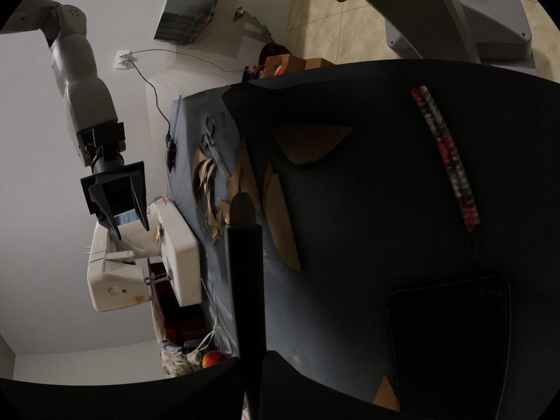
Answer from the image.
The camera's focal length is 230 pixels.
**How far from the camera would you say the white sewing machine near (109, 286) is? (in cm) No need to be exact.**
36

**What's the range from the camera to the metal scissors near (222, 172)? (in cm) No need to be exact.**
33

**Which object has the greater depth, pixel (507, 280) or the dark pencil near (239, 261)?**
pixel (507, 280)

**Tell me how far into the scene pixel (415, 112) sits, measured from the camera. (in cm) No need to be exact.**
11

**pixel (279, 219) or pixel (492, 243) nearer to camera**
pixel (492, 243)

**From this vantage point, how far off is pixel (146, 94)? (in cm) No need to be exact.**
111

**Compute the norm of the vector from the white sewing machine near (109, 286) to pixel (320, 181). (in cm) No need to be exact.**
45

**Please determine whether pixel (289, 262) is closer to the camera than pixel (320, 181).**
no

